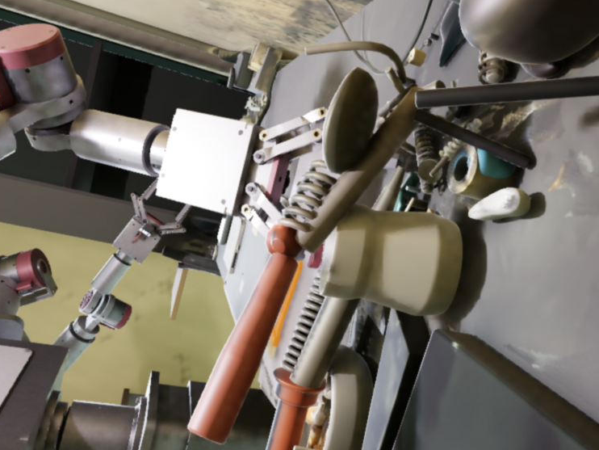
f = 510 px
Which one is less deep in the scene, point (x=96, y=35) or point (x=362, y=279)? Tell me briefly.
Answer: Point (x=362, y=279), it seems.
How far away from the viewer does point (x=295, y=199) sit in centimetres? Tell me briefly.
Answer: Its depth is about 30.4 centimetres.
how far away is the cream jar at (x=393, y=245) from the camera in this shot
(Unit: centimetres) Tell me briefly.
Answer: About 30.0 centimetres.
